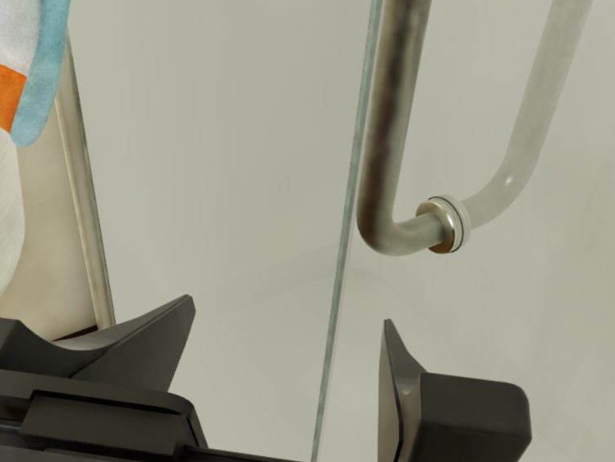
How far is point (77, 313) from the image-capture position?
4.409 ft

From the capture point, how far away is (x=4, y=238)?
1.913 feet

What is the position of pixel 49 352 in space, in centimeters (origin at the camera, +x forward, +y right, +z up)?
(14.2, -5.9, -2.8)

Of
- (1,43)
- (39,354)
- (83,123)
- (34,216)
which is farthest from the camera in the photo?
(34,216)

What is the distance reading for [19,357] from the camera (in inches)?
5.14

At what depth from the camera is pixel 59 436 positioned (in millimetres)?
113

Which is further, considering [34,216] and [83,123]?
[34,216]

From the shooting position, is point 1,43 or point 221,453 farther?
point 1,43

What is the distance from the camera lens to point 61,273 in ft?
4.146

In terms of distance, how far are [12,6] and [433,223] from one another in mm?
346

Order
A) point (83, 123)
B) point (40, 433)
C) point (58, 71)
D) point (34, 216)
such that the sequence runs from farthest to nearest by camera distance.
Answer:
point (34, 216) → point (83, 123) → point (58, 71) → point (40, 433)

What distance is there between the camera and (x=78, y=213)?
117.8cm

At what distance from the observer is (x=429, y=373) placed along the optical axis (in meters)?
0.119

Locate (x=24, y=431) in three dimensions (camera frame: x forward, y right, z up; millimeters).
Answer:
(113, -51, -36)

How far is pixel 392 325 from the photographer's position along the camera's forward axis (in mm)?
222

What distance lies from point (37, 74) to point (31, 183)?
716 millimetres

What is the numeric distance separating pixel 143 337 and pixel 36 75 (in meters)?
0.346

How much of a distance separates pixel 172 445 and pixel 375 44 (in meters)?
0.293

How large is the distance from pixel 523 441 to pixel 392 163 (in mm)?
187

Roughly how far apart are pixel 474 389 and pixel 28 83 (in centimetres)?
44.5

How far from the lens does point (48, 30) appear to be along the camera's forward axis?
0.475m

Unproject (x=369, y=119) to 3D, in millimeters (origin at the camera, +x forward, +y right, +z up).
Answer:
(281, 28, 50)

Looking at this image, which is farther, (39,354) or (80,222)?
(80,222)
